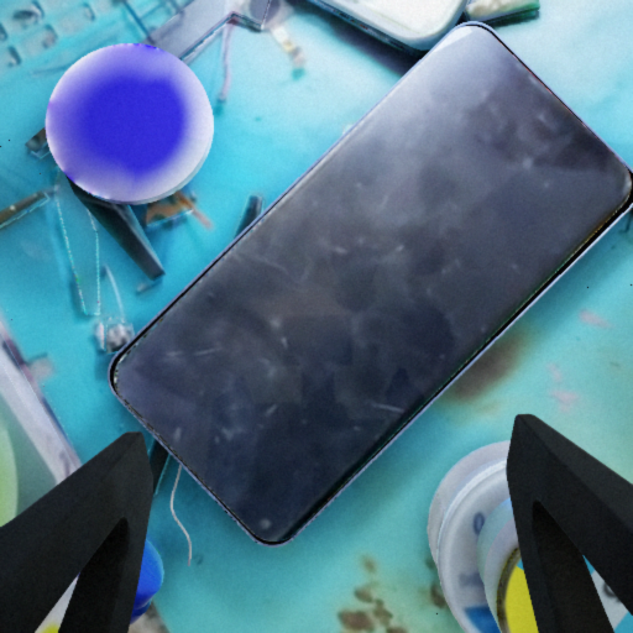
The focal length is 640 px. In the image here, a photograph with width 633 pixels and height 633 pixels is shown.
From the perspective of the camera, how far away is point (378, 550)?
200mm

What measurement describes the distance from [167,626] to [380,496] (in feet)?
0.257

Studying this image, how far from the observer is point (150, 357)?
0.628 ft

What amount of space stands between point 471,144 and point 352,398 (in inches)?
3.34

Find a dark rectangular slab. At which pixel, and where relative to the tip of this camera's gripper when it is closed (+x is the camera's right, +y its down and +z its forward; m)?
(517, 317), offset (0.058, -0.024, 0.076)

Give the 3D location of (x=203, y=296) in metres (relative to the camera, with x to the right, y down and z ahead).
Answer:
(-0.034, -0.006, 0.192)

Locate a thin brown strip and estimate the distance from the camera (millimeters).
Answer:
(5, 216), 207 millimeters

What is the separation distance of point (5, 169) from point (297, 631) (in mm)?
176

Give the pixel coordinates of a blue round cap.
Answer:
(127, 103)

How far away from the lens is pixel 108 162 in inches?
7.43

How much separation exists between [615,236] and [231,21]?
0.142m

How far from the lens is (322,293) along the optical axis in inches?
7.56

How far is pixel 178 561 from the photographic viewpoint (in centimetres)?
20.2

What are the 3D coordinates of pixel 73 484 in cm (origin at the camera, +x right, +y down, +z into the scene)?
(-3.5, 2.4, 9.2)

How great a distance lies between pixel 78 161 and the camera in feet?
0.619

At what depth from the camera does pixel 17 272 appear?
0.687ft

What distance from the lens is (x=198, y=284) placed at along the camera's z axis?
19.2cm
